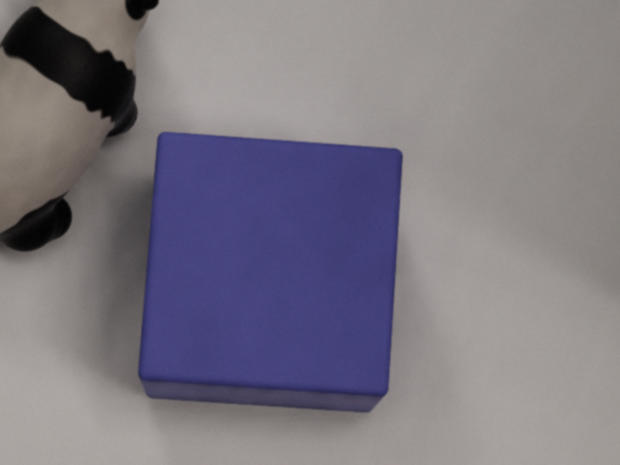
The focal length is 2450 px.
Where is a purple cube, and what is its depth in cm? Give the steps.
Pixel: (253, 290)
Opposite edges: (261, 405), (279, 139)
Size in pixels = √((279 - 261)² + (405 - 139)²) = 267 px
True size ≈ 6.8 cm
Depth = focal length × true size / size in pixels = 2450 × 6.8 / 267 = 62.4 cm
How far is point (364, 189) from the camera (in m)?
0.589
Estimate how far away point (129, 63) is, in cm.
61.6
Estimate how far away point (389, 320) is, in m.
0.583
